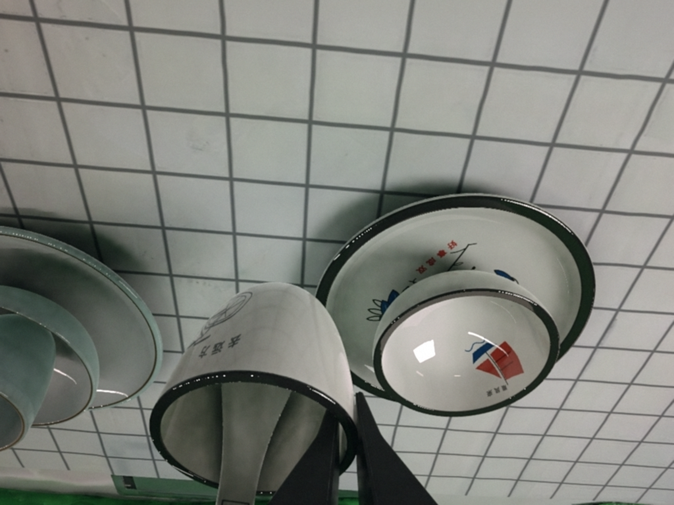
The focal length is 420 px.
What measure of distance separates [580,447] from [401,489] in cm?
38.6

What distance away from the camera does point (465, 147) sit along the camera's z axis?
25.0cm

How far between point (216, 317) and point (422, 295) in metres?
0.12

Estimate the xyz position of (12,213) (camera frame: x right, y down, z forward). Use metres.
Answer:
(-0.214, -0.026, 0.279)

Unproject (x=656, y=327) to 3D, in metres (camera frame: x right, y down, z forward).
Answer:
(0.245, 0.057, 0.325)

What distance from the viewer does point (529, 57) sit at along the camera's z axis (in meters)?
0.22

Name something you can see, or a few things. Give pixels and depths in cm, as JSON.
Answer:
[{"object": "white bowl", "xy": [451, 356], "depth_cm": 31.1}]

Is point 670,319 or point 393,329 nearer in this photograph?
point 393,329

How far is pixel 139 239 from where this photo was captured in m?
0.29

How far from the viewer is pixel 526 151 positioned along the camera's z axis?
25.1 centimetres

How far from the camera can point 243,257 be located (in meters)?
0.30

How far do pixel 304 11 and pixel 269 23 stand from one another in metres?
0.02

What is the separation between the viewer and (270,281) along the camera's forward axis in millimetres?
307

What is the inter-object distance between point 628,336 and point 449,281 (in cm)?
19.3

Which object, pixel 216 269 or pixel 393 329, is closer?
pixel 393 329

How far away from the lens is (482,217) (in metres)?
0.27

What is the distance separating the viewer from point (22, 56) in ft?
0.74

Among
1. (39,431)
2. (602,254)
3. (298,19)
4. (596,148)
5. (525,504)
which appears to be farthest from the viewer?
(525,504)
